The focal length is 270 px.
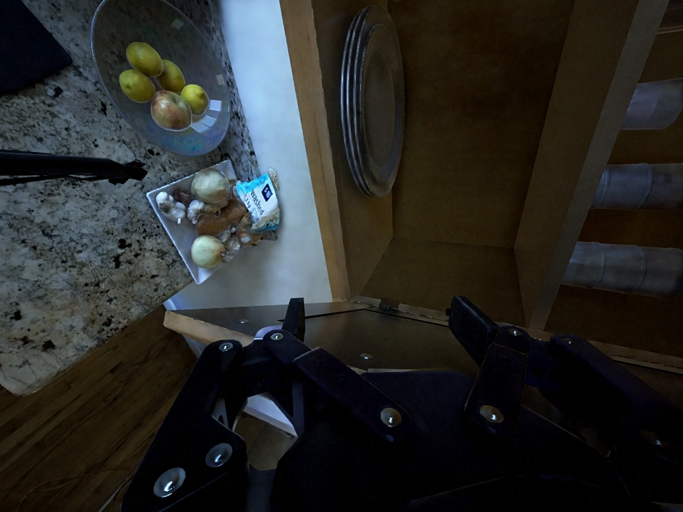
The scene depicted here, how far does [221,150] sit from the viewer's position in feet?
2.649

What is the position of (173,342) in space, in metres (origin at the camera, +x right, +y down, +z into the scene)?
(-1.077, 0.552, 1.717)

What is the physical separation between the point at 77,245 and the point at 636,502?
75.3cm

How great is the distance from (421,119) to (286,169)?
39.6 centimetres

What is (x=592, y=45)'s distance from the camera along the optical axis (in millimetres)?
314

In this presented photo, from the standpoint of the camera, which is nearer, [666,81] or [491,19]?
[666,81]

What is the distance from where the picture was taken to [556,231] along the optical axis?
0.352 metres

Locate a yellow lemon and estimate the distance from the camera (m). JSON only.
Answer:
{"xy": [153, 68], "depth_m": 0.547}

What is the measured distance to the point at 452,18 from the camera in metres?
0.473

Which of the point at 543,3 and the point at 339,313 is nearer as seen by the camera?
the point at 339,313

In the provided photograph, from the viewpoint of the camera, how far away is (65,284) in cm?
52.3

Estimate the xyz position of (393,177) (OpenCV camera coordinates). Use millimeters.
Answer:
(106, -161, 551)

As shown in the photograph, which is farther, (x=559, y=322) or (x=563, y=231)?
(x=559, y=322)

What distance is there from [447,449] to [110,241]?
742mm

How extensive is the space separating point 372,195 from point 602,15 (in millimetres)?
331

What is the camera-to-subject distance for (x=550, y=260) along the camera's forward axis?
36.1cm

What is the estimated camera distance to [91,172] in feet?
0.271

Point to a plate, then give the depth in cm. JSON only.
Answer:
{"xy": [377, 153], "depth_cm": 44.3}

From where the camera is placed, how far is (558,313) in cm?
45.4
